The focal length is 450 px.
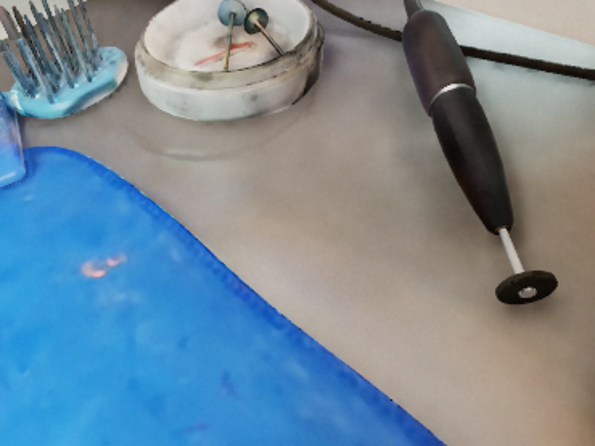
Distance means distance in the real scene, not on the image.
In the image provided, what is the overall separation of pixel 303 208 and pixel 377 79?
0.091 meters

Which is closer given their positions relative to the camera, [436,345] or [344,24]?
[436,345]

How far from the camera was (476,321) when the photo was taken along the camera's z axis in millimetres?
143

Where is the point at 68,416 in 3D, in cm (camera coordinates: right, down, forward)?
(-6.5, 5.5, 11.6)

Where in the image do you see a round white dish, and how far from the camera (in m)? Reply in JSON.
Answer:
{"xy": [164, 55], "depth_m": 0.236}

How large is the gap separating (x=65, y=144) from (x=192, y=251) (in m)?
0.095

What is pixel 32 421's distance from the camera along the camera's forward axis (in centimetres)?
11.5

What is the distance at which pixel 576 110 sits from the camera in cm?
21.3

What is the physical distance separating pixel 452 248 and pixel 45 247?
145mm

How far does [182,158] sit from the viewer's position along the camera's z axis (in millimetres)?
194

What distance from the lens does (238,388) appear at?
0.404 ft

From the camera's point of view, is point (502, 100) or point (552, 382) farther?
point (502, 100)

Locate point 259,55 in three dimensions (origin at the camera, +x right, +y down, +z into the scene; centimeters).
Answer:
(-2.1, -8.2, 23.7)

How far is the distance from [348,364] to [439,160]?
98mm

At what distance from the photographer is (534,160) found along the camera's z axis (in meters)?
0.192

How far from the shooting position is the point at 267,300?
0.481 feet

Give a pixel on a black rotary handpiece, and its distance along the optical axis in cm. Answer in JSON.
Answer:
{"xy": [443, 99], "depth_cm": 19.1}

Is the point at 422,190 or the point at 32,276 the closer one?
the point at 32,276

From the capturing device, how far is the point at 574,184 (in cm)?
18.3
